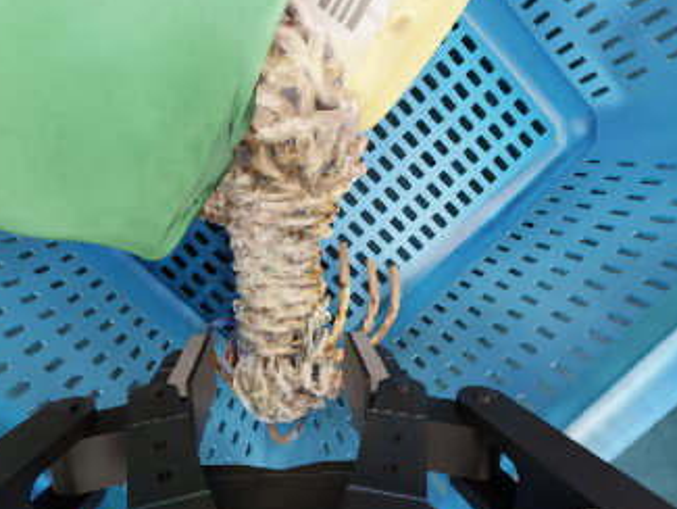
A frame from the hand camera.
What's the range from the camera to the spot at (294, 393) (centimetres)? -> 18.5
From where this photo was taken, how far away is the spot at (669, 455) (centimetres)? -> 24.9
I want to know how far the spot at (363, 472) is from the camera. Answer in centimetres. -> 7.4
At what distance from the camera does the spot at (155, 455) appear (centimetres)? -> 7.5
